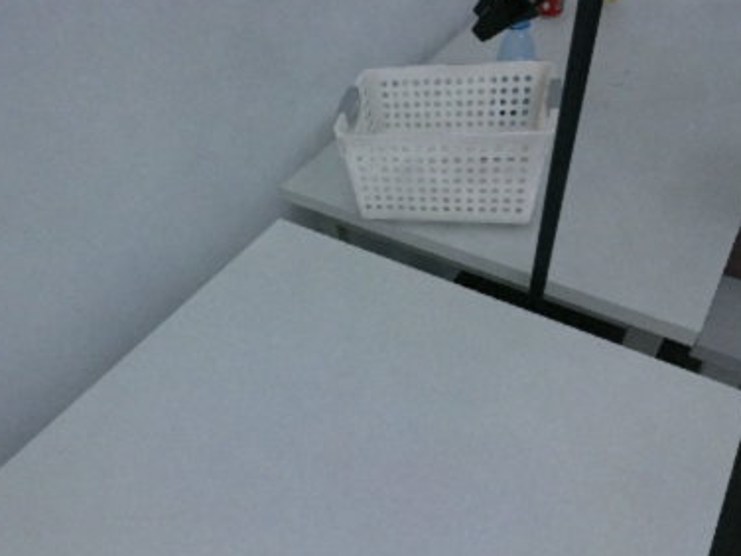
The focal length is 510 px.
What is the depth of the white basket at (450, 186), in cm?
59.1
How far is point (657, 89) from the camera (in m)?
0.839
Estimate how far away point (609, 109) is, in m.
0.821
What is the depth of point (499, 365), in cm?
53.2
